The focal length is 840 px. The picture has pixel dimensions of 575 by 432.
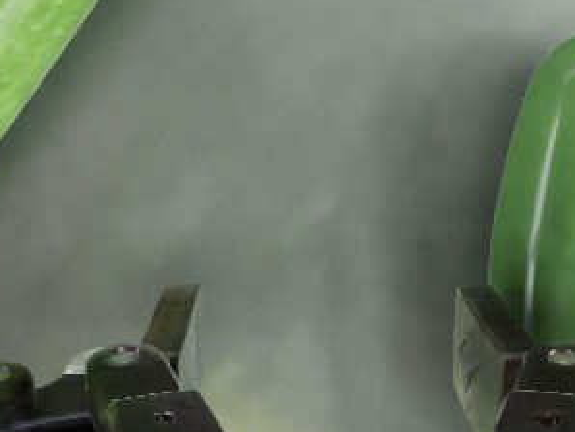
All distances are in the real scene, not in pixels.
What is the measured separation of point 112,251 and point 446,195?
0.258ft

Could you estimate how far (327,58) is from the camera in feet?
0.611

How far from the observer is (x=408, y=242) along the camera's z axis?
0.643ft

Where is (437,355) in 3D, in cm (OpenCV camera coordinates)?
(3.6, 3.3, 20.2)

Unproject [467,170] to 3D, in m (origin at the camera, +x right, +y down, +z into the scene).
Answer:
(0.042, -0.011, 0.192)

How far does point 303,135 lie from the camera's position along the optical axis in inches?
7.49

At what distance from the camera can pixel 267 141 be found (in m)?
0.191

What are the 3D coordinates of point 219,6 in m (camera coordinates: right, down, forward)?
(-0.015, -0.046, 0.184)

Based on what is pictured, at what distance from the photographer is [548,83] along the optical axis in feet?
0.557

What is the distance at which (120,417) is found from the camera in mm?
100

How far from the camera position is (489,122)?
0.623 ft

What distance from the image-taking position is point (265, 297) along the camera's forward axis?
0.652 feet

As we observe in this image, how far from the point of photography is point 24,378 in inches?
4.74
